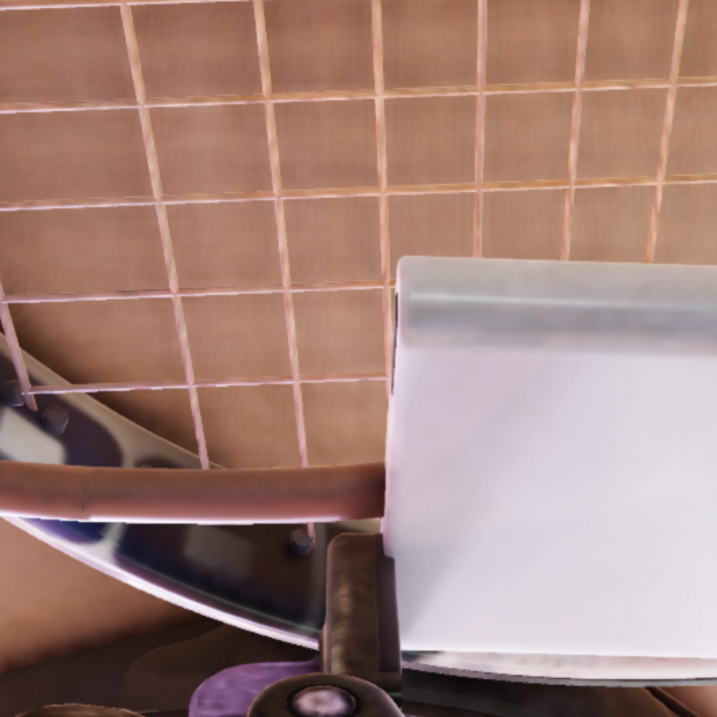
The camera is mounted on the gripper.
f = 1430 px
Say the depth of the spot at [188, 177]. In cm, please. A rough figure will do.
18 centimeters.
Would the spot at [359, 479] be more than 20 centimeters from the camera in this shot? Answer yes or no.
No.
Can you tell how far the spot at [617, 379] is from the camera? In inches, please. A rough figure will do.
5 inches.
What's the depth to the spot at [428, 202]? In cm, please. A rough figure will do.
19 centimeters.
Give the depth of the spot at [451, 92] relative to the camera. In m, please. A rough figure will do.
0.16 meters.
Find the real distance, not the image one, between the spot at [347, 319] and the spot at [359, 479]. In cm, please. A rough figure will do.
5 centimeters.
